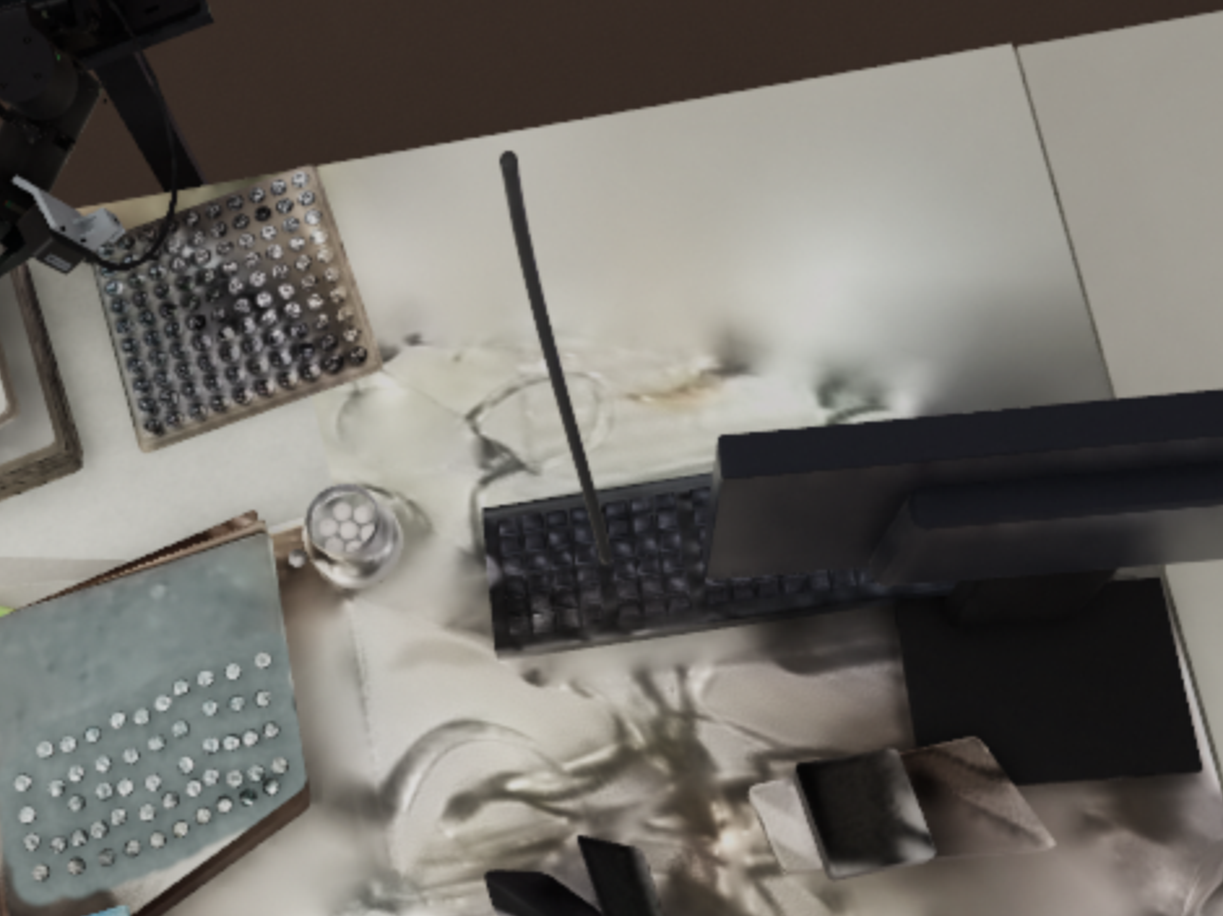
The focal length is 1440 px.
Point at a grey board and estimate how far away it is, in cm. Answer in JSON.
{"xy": [139, 651], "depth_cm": 112.2}
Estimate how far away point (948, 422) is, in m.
0.769
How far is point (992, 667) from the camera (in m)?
1.051
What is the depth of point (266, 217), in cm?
126.8
